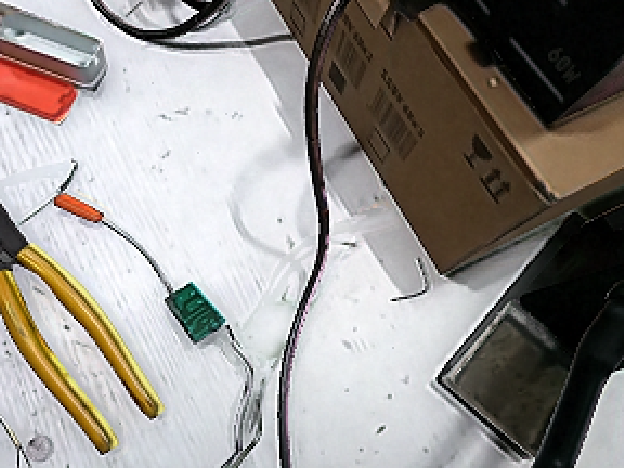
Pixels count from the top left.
Find the depth of the black soldering iron located at column 594, row 371. Give it in centimetres. A rough figure will do.
21
Of the point at column 440, row 215 and the point at column 408, row 5, which has the smaller depth?
point at column 408, row 5
What's the range from the camera to the point at column 42, row 278? Give it in centimetres. A rough figure will do.
24
